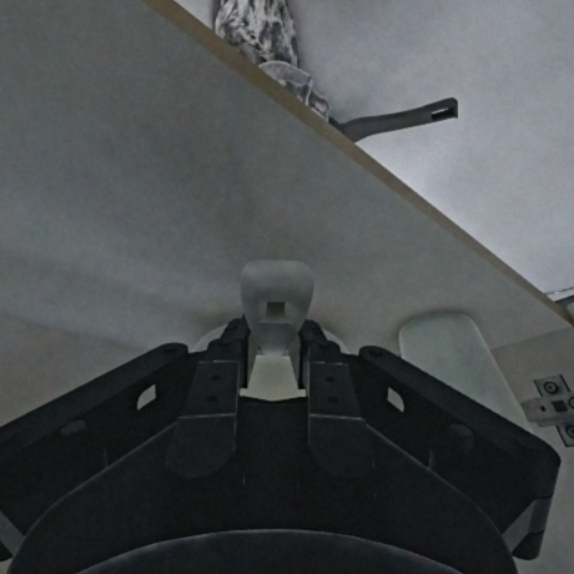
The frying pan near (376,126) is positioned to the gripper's right.
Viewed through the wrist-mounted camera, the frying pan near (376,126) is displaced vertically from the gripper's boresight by 6.9 in up.
